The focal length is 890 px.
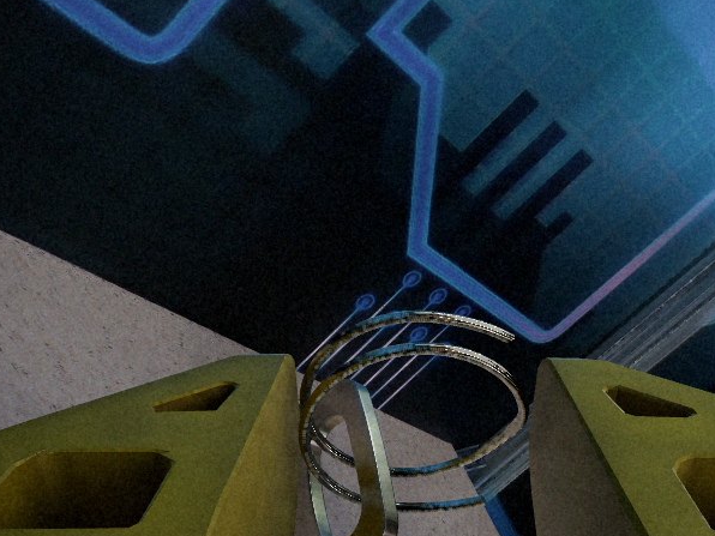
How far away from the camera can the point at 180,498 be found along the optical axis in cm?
5.4

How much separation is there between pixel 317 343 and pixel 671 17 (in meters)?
0.374

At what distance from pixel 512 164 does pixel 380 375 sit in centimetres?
22.9

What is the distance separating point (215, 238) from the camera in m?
0.640

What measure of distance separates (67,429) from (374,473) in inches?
1.17

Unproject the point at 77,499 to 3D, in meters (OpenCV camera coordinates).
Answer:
(-0.020, 0.017, 0.064)

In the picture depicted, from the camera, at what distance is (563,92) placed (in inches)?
26.18

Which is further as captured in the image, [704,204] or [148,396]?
[704,204]

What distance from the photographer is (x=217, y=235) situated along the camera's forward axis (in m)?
0.640

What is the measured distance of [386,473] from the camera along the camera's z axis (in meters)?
0.083

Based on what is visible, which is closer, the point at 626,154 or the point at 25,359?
the point at 25,359

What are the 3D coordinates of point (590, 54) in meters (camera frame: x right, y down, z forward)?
(0.171, -0.157, 0.651)

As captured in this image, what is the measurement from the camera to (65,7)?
50.7 cm

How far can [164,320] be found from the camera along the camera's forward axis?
0.646m

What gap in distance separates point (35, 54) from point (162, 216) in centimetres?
13.9

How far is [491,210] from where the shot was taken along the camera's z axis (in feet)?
2.346

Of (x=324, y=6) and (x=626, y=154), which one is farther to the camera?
(x=626, y=154)
